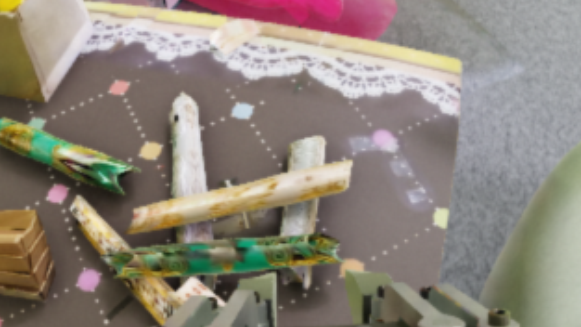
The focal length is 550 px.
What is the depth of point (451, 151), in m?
0.353
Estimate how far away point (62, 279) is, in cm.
30.9
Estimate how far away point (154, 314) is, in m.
0.295
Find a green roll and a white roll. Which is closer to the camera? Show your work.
Green roll: pixel (127, 261), depth ~ 29.4 cm
White roll: pixel (180, 129), depth ~ 34.4 cm
Compare the depths: 29.4 < 34.4
Answer: green roll
